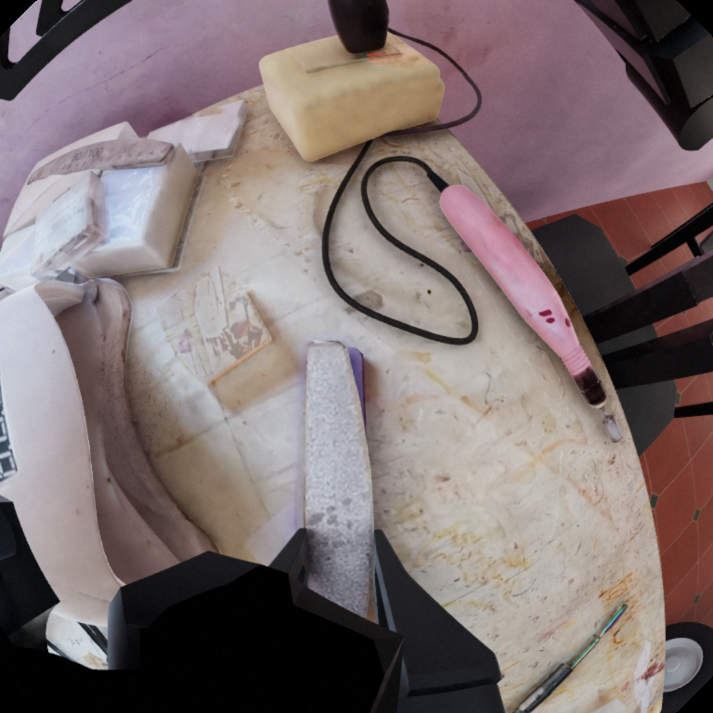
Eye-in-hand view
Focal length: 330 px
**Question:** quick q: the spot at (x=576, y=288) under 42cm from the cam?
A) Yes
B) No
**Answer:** B)

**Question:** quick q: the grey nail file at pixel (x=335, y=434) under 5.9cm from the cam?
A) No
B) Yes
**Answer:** A)

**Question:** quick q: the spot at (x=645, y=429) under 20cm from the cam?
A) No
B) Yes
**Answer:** A)

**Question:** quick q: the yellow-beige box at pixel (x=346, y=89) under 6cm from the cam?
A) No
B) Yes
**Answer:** A)

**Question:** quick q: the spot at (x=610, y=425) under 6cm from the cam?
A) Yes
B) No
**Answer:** B)

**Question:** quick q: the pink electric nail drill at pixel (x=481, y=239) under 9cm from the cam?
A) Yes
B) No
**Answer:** B)

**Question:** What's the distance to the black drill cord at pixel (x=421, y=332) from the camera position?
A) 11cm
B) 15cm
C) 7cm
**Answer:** B)

